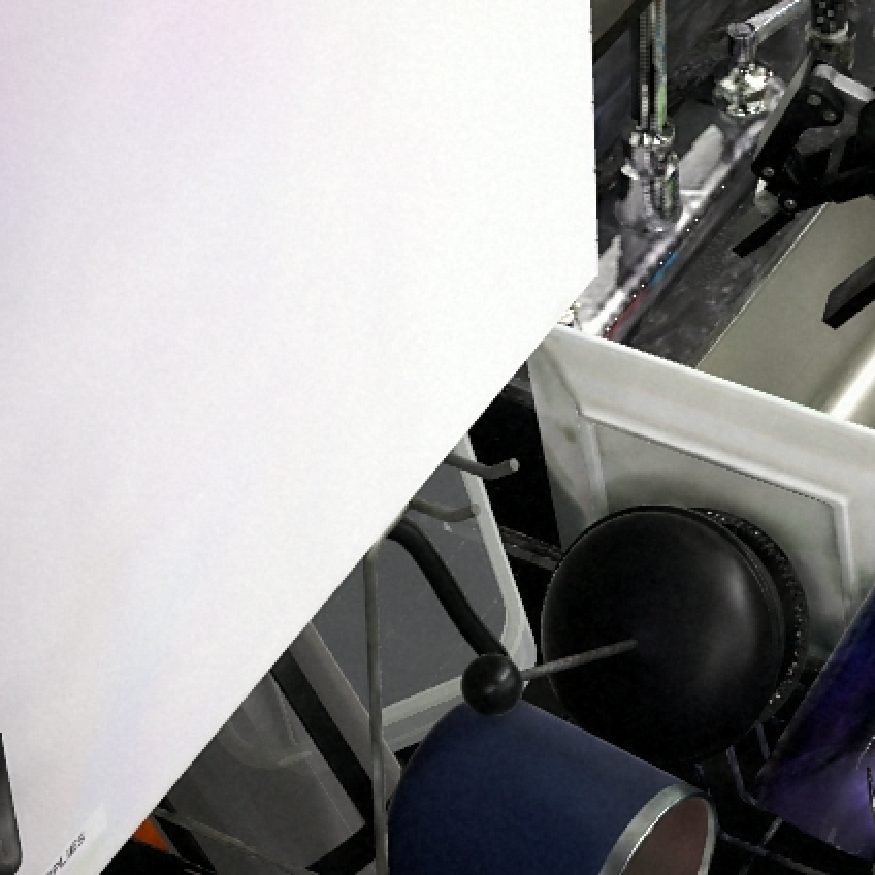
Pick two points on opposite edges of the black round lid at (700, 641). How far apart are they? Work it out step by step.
Real size ~ 11.2 cm
Edge pixels: (544, 595), (802, 672)
Apparent size = sqrt((802 - 544)**2 + (672 - 595)**2) = 269 px
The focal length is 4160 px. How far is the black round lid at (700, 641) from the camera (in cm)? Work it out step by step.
Depth = focal length * real size / apparent size = 4160 * 11.2 / 269 = 173.2 cm
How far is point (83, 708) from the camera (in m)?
1.144
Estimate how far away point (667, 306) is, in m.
2.054
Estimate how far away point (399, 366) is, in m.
1.258
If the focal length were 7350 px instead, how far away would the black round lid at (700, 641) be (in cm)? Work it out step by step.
Depth = focal length * real size / apparent size = 7350 * 11.2 / 269 = 306.0 cm
